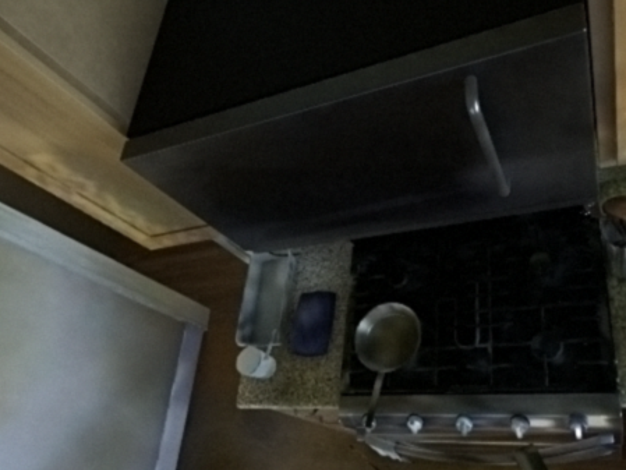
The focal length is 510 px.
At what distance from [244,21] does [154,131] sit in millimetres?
250

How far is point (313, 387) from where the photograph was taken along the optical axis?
62.02 inches

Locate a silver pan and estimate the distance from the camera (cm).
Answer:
(388, 325), 150.1 cm

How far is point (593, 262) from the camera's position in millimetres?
1295

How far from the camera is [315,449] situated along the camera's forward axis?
7.986 feet

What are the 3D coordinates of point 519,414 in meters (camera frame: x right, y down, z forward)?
(0.535, 0.469, 1.211)

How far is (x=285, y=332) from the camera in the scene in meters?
1.729

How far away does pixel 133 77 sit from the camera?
3.378 ft

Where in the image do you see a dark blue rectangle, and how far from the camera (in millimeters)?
[303, 334], 1658 millimeters

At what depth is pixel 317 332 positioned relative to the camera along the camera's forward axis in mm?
1622

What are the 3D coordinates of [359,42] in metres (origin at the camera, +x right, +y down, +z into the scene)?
(0.075, -0.271, 0.776)

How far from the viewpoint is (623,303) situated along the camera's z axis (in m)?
1.224

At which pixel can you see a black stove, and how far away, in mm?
[352,294], 1638 mm

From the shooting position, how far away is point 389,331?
1.489 meters
